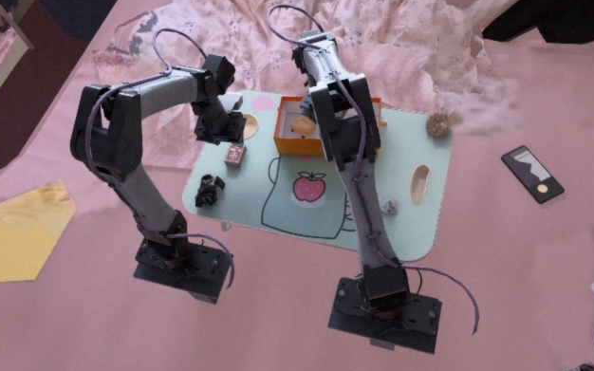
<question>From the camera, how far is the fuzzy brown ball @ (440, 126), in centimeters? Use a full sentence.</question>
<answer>Along the camera's viewing axis, the fuzzy brown ball @ (440, 126) is 115cm out.</answer>
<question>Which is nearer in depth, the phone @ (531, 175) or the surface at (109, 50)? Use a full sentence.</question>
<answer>Between the phone @ (531, 175) and the surface at (109, 50), the one closer to the camera is the phone @ (531, 175).</answer>
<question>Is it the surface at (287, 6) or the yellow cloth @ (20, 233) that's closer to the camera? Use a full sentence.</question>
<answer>The surface at (287, 6) and the yellow cloth @ (20, 233) differ in depth, and the closer of them is the surface at (287, 6).</answer>
